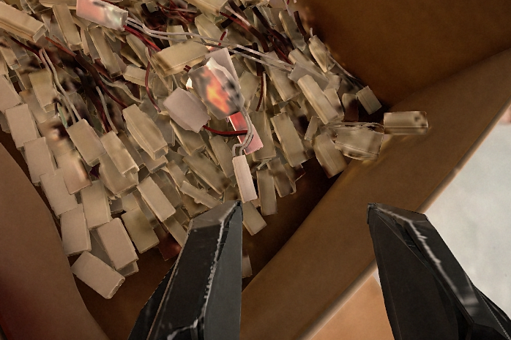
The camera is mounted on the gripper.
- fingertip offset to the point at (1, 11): 16.1 centimeters to the left, then 4.3 centimeters up, then 13.9 centimeters forward
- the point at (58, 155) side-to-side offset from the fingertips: 12.7 centimeters to the left
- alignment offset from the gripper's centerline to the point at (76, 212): 11.1 centimeters to the left, then 5.2 centimeters down
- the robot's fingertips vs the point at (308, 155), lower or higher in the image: lower
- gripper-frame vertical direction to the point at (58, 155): down
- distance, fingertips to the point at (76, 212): 15.0 centimeters
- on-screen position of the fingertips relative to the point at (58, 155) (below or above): below
